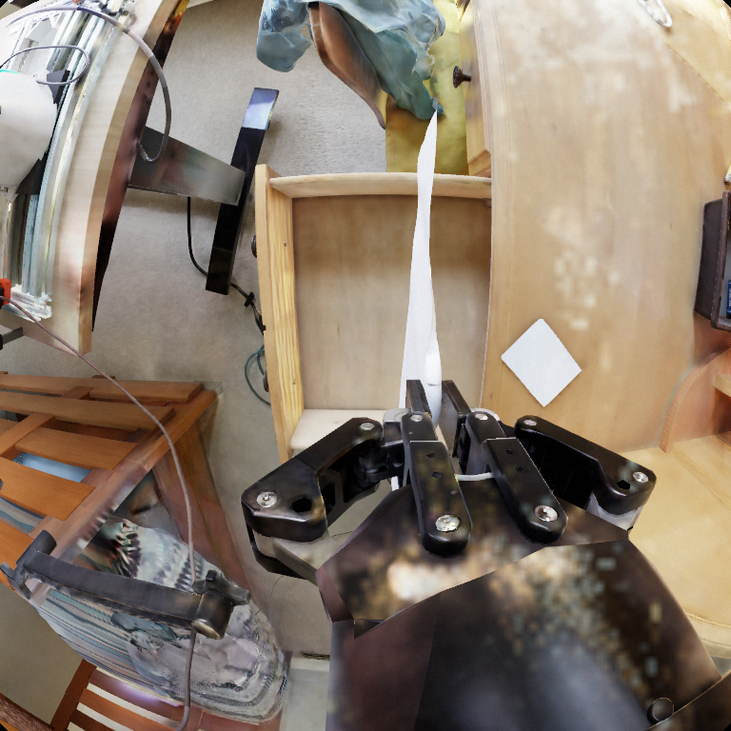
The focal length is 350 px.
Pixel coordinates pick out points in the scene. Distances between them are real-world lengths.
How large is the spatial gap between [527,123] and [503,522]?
0.35 metres

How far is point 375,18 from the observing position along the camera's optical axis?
231mm

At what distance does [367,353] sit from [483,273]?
0.664 feet

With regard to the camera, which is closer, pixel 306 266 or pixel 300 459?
pixel 300 459

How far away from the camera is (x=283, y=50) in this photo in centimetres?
35.3

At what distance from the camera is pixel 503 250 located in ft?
1.01

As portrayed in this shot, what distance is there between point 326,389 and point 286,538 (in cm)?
45.3

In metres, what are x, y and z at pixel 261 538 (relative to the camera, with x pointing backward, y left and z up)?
(-0.083, 0.028, -0.046)

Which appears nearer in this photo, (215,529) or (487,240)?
(487,240)

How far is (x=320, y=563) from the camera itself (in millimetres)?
76

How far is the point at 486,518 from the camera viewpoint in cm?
8.1

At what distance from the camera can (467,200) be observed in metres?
0.43

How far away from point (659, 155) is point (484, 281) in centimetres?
30.3

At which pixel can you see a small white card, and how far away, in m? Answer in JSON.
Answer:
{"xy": [547, 373], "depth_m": 0.345}

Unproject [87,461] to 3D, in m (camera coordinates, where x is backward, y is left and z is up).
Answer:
(-0.668, 0.698, -0.240)

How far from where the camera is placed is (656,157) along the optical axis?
25.5cm

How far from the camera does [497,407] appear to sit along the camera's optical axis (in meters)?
0.36

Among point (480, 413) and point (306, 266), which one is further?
point (306, 266)
